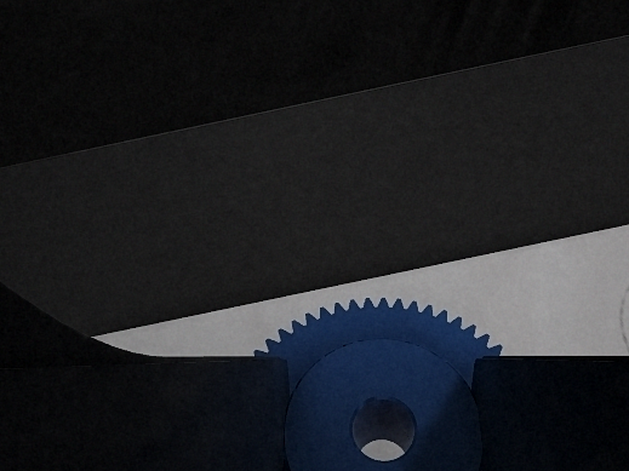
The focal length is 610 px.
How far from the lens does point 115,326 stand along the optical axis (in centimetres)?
22.9

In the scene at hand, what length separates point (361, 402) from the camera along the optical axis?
0.10 m

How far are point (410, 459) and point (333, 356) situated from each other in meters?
0.02

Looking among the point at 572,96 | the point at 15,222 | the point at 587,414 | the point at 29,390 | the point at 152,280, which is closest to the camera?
the point at 29,390

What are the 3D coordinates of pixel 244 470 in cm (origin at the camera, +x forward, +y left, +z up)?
(7.3, 0.8, -2.8)

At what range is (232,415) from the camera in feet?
0.22

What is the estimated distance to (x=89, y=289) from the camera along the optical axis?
9.42 inches

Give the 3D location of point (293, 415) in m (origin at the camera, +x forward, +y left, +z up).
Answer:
(0.103, 0.003, -0.030)

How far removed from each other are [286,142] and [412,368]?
0.19 m

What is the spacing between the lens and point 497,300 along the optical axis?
21.4 centimetres

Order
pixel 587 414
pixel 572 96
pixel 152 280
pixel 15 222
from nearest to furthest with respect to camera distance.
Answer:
1. pixel 587 414
2. pixel 152 280
3. pixel 15 222
4. pixel 572 96

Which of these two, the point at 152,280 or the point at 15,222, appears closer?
the point at 152,280

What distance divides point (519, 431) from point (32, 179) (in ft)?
0.83

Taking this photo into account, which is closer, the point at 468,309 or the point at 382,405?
the point at 382,405

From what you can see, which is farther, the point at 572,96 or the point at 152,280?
the point at 572,96

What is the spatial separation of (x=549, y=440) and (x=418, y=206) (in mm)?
189

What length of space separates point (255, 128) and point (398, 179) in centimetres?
7.3

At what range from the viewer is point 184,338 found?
216 millimetres

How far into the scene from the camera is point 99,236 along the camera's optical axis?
0.25 metres

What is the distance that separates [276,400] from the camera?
3.67 inches

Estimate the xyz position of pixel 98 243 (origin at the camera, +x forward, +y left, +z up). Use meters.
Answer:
(0.252, 0.086, -0.003)

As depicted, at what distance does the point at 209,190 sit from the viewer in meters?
0.27
